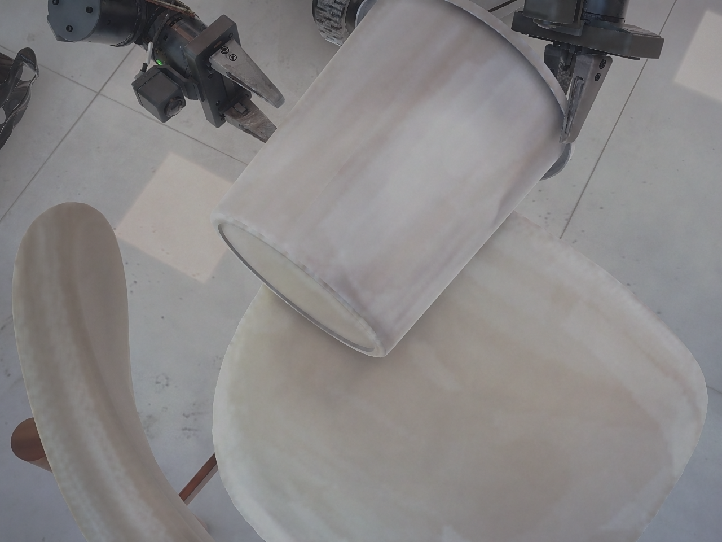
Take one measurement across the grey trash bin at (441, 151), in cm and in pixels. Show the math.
Actual size ≈ 29.3 cm
Edges: (288, 303), (509, 27)
Size in the image = √((509 − 288)² + (303 − 27)²) = 354 px
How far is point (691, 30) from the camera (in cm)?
140.4
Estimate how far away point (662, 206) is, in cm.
127.7
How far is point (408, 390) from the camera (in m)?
0.716
